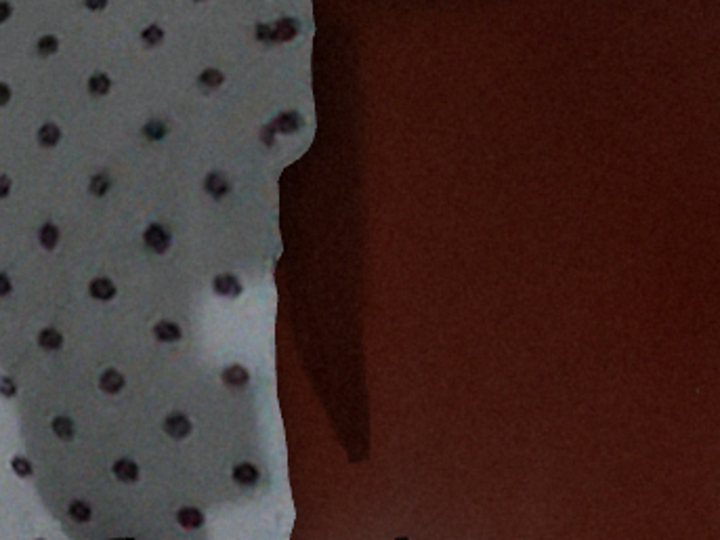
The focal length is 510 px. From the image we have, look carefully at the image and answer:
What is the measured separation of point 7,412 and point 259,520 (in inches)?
2.97

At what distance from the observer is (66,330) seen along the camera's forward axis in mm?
117

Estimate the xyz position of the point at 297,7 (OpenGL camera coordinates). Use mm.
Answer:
(-16, 74, -131)

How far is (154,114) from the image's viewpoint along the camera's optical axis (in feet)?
0.396

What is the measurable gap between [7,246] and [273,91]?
84mm

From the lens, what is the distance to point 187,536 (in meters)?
0.123

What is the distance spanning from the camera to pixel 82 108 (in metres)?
0.117

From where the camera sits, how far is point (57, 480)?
117 millimetres

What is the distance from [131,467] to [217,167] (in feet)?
0.273

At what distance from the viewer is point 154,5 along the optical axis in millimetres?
120

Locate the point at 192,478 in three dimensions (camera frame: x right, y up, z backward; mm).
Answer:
(-42, -56, -124)

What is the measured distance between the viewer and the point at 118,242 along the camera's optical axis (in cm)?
12.0

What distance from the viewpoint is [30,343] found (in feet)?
0.379

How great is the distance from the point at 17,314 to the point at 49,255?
1.9cm

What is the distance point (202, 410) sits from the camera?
12.5 centimetres

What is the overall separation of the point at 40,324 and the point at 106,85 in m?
0.067

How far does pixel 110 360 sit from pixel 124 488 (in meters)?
0.036

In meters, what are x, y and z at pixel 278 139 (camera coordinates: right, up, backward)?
(-0.021, 0.034, -0.130)
